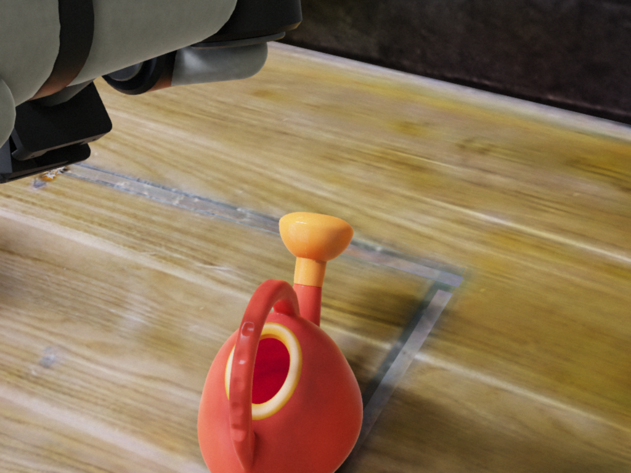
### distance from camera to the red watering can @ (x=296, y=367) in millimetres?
857 millimetres

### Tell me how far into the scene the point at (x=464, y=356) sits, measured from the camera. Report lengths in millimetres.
966 millimetres

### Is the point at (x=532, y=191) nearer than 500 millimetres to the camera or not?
no

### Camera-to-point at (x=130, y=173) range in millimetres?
1175 millimetres

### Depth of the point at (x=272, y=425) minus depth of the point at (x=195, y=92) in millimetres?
-414 millimetres

